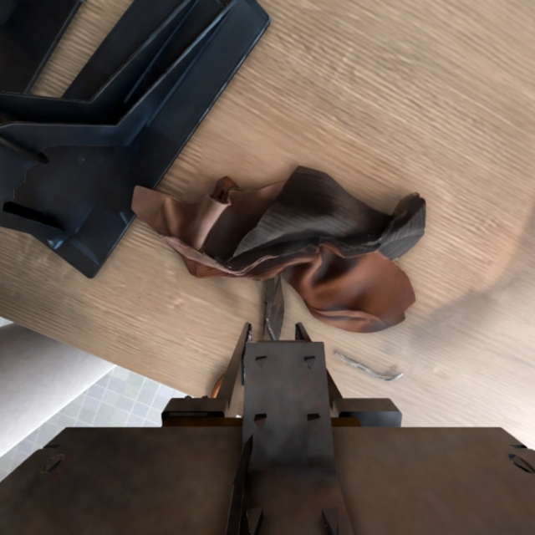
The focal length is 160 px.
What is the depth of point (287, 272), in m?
0.164
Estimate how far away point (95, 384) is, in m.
1.025
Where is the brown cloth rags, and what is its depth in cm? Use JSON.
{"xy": [349, 226], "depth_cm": 14.1}
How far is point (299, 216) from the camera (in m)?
0.135
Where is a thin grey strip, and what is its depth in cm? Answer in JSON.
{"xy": [348, 361], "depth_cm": 18.5}
